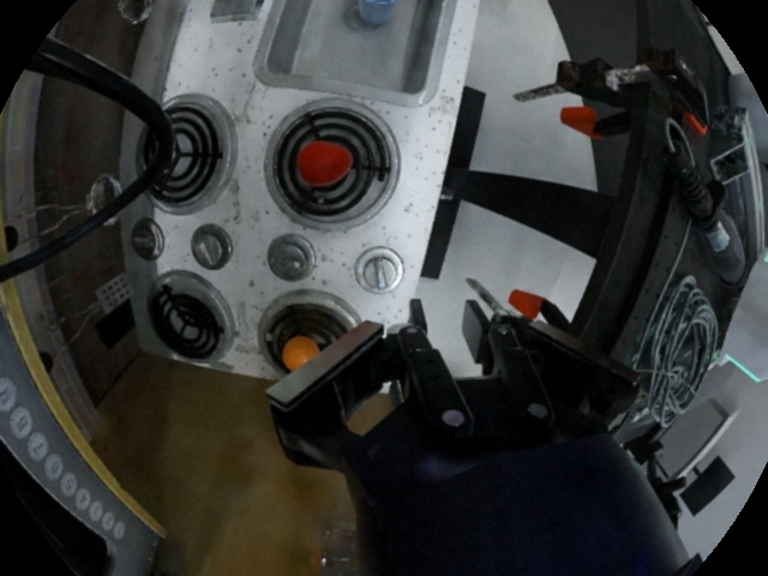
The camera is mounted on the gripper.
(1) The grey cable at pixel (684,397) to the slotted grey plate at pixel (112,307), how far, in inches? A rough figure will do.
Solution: 24 inches
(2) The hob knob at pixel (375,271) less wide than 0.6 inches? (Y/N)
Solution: N
